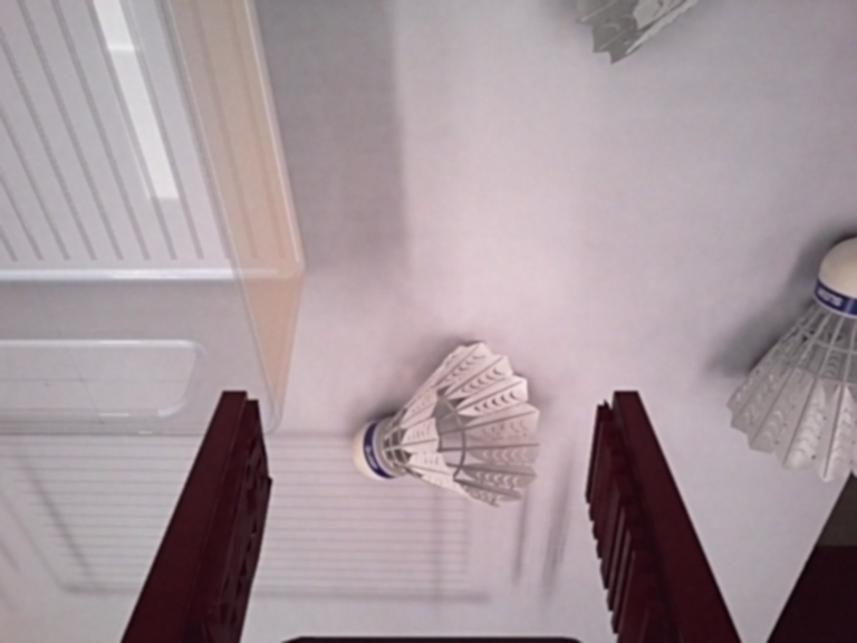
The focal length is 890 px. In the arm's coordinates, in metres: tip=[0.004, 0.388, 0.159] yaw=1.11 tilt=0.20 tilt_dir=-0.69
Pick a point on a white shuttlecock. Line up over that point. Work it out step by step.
White shuttlecock: at (843, 264)
Going straight down, the gripper lands at: (454, 15)
Gap right in the picture ≈ 0.131 m
Gap up in the picture ≈ -0.076 m
Picture right, in the arm's axes = (cos(yaw), sin(yaw)) = (cos(1.11), sin(1.11)) = (0.445, 0.896)
Picture up, in the arm's axes = (-sin(yaw), cos(yaw)) = (-0.896, 0.445)
Move = gap right * picture right + gap up * picture up = 0.131 * (0.445, 0.896) + (-0.076) * (-0.896, 0.445) = (0.126, 0.084) m
Target = tip + move = (0.004, 0.388) + (0.126, 0.084) = (0.130, 0.472) m
Distance to move = sqrt(0.126^2 + 0.084^2) = 0.151 m
Already lined up (within 0.02 m)? 0.151 >= 0.02, so no
